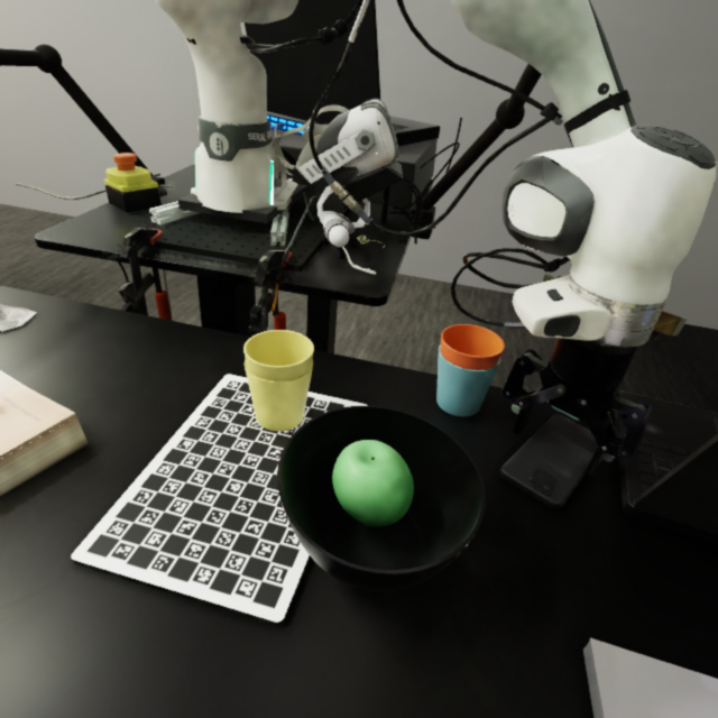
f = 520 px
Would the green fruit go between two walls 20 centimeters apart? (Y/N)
Y
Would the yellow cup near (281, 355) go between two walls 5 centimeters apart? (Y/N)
N
